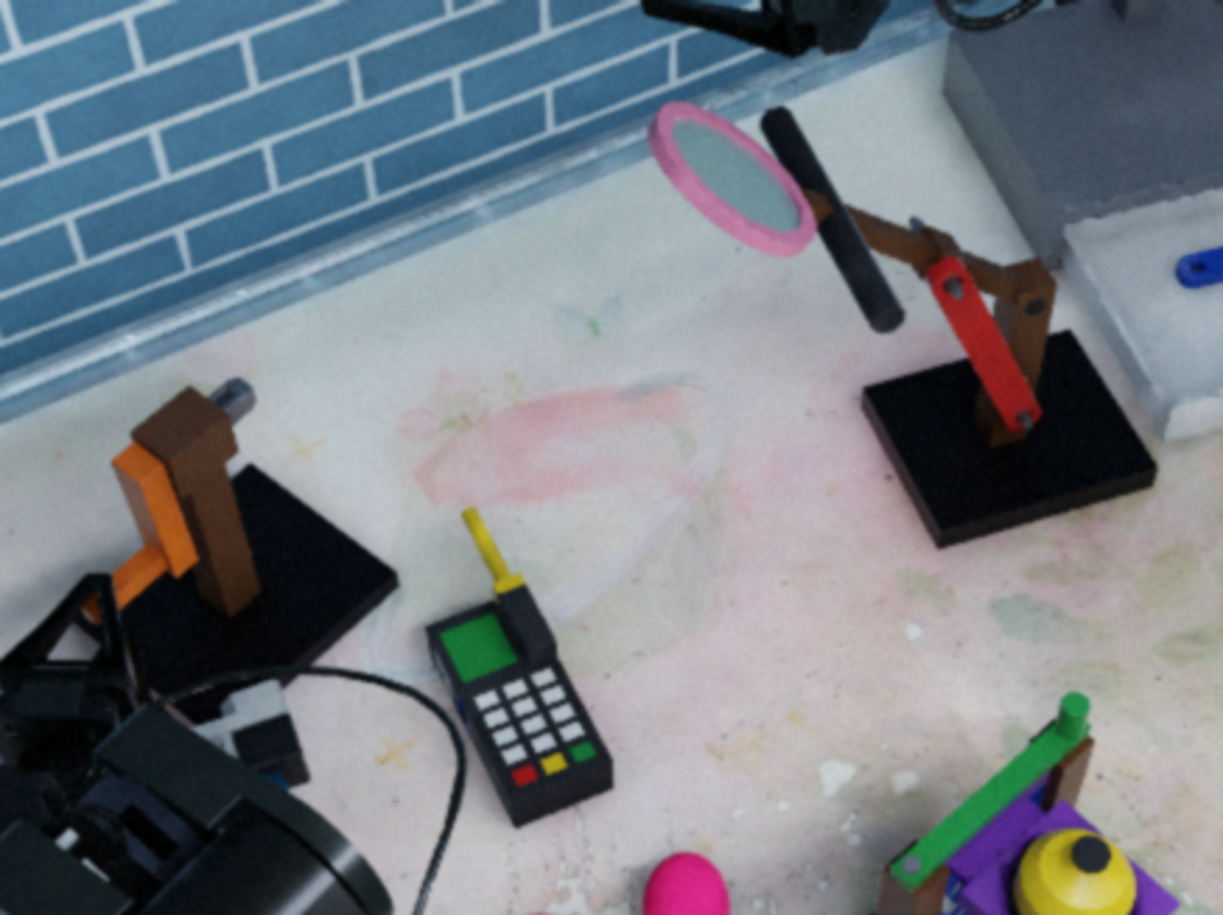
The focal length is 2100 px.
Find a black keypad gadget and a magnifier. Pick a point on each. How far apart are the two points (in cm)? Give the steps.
Black keypad gadget: pixel (499, 717), depth ~ 107.8 cm
Magnifier: pixel (922, 412), depth ~ 119.4 cm
Difference across the image ~ 29.0 cm
Depth difference = 119.4 - 107.8 = 11.6 cm
Distance = sqrt(difference across the image**2 + depth difference**2) = sqrt(29.0**2 + 11.6**2) = 31.2 cm
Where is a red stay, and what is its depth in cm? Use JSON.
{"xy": [992, 351], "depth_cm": 108.9}
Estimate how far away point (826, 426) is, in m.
1.216
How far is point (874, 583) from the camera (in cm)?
114.9
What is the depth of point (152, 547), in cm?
107.9
